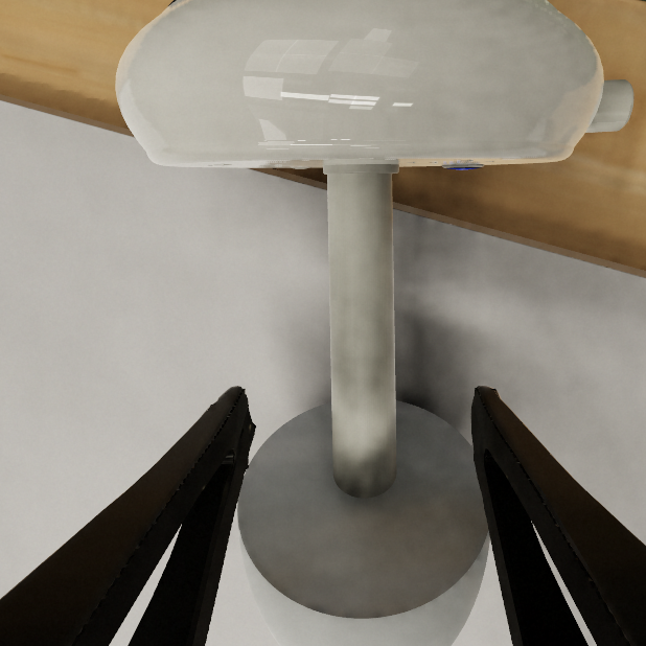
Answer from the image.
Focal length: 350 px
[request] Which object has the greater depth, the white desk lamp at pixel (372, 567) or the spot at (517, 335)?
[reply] spot at (517, 335)
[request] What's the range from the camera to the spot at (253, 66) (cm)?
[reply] 4.4
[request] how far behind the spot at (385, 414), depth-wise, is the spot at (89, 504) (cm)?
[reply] 15.4
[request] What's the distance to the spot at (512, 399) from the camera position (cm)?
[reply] 16.5
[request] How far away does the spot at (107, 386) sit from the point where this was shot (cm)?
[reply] 23.0
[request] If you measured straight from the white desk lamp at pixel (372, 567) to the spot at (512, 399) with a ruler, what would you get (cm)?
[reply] 9.4
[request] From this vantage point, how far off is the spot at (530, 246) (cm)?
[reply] 13.2
